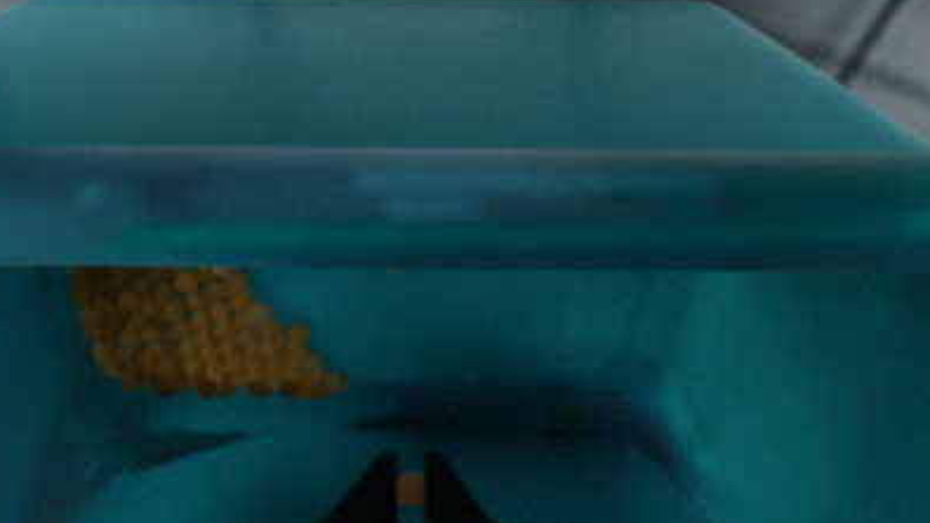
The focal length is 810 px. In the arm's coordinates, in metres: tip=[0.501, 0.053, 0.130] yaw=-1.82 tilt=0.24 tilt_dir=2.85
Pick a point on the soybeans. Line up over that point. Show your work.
Soybeans: at (151, 363)
Going straight down, the gripper lands at: (417, 249)
Error right in the image ≈ -0.071 m
Error up in the image ≈ -0.034 m
Image right, in the arm's axes = (cos(yaw), sin(yaw)) = (cos(-1.82), sin(-1.82)) = (-0.247, -0.969)
Image up, in the arm's axes = (-sin(yaw), cos(yaw)) = (0.969, -0.247)
Move = error right × image right + error up × image up = -0.071 × (-0.247, -0.969) + (-0.034) × (0.969, -0.247) = (-0.015, 0.077) m
Goal = tip + move = (0.501, 0.053) + (-0.015, 0.077) = (0.486, 0.130) m
Length of the move = √((-0.015)² + 0.077²) = 0.078 m
Lined up before moving (within 0.02 m)? 0.078 ≥ 0.02, so no
